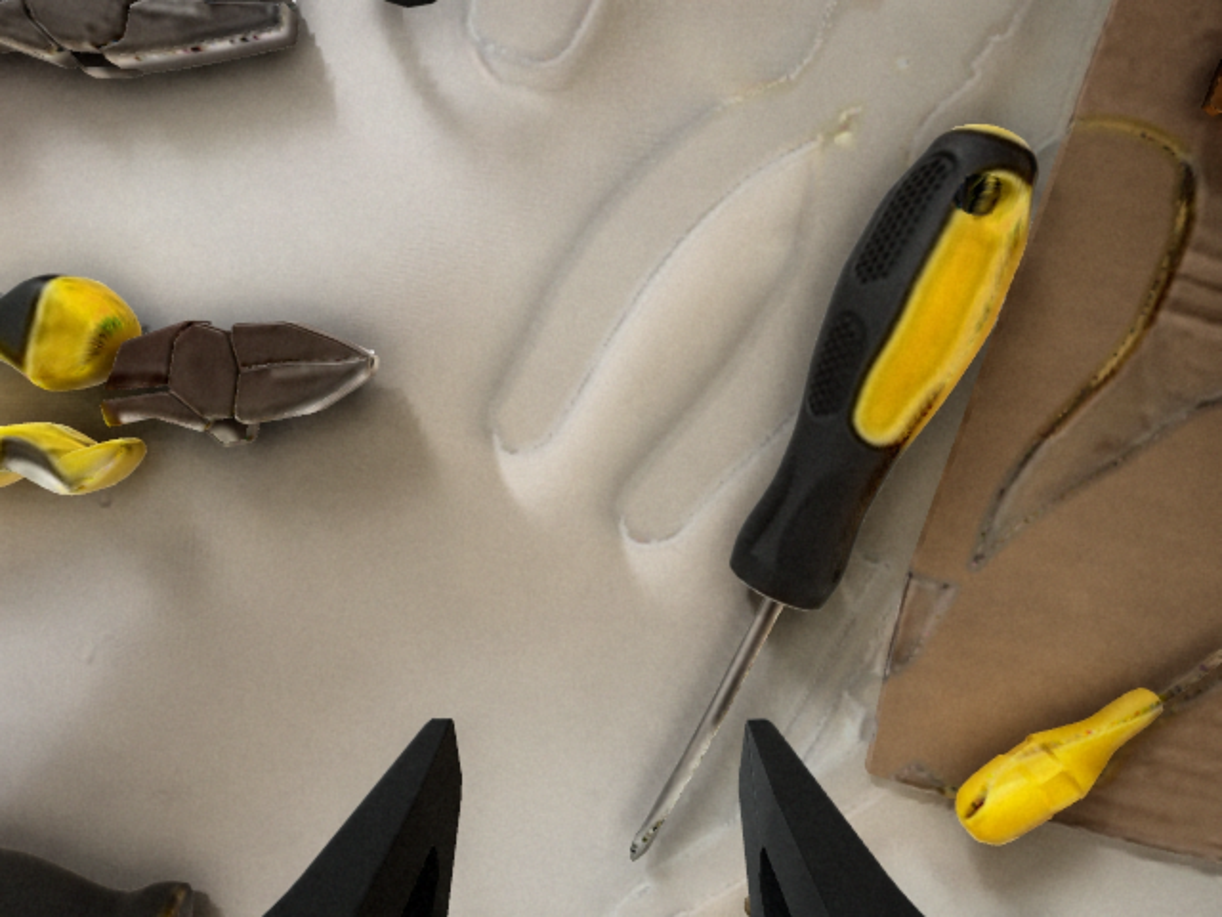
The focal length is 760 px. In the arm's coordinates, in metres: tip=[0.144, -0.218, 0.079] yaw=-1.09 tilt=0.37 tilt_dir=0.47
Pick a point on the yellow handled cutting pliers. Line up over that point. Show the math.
Yellow handled cutting pliers: at (84, 329)
Spot straight below the gripper: (602, 589)
Gap right in the picture ≈ -0.099 m
Gap up in the picture ≈ 0.057 m
Picture right, in the arm's axes = (cos(yaw), sin(yaw)) = (cos(-1.09), sin(-1.09)) = (0.462, -0.887)
Picture up, in the arm's axes = (-sin(yaw), cos(yaw)) = (0.887, 0.462)
Move = gap right * picture right + gap up * picture up = -0.099 * (0.462, -0.887) + 0.057 * (0.887, 0.462) = (0.005, 0.114) m
New position = tip + move = (0.144, -0.218) + (0.005, 0.114) = (0.149, -0.104) m
Distance to move = sqrt(0.005^2 + 0.114^2) = 0.114 m
Lined up before moving (within 0.02 m)? 0.114 >= 0.02, so no
